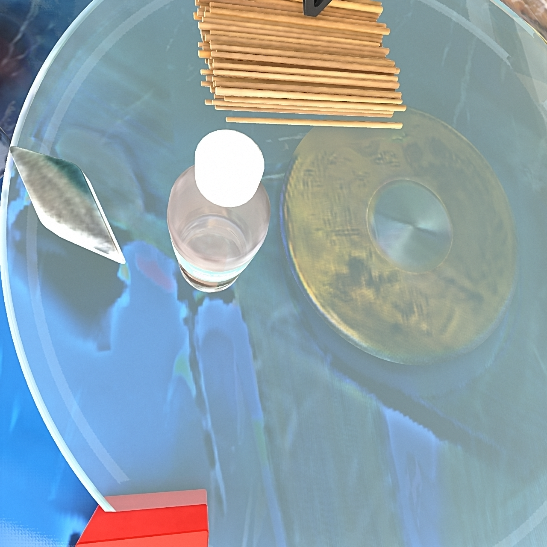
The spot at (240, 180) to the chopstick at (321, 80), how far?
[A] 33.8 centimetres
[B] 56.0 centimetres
[A]
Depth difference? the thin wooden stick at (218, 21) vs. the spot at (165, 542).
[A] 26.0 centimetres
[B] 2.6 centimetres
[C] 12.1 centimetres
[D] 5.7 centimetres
[C]
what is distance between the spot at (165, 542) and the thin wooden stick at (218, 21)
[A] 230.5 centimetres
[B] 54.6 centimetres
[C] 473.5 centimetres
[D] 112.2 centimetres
[B]
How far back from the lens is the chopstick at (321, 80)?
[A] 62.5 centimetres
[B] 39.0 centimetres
[B]
